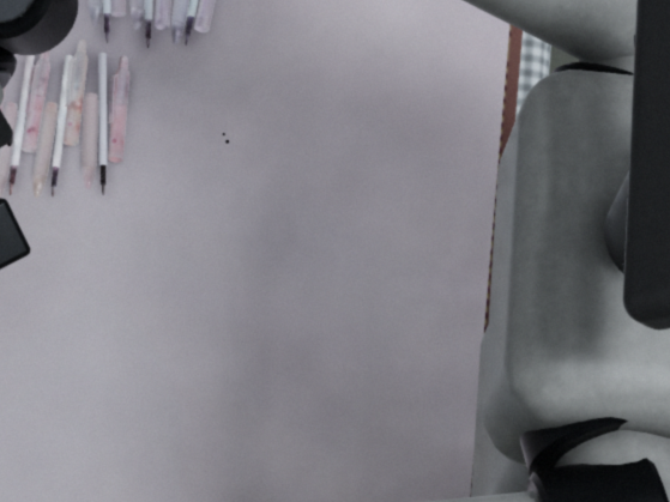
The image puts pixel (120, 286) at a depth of 2.22 meters.
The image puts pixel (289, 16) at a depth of 2.30 meters.
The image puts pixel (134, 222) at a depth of 2.23 meters.
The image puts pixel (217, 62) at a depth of 2.28 meters.
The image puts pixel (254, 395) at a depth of 2.20 meters.
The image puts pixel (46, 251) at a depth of 2.22 meters.
